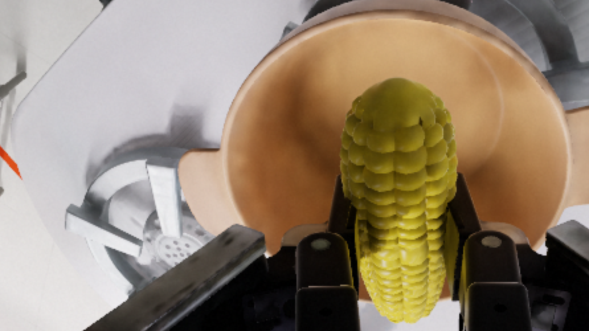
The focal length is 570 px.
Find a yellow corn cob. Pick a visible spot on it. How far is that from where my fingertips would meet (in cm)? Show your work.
Where the fingertips would meet: pixel (399, 198), depth ≈ 17.5 cm
Yellow corn cob: pixel (397, 115), depth ≈ 13.5 cm
Ahead = object depth − fingertip depth = 13.5 − 17.5 = -4.0 cm
Right of the fingertips ≈ -0.2 cm
Down from the fingertips ≈ -2.5 cm
Total distance = √(ahead² + right² + down²) = √((-4.0)² + (-0.2)² + (-2.5)²) = 4.7 cm
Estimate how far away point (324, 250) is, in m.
0.126
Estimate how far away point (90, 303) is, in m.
1.720
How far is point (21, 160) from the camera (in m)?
0.294
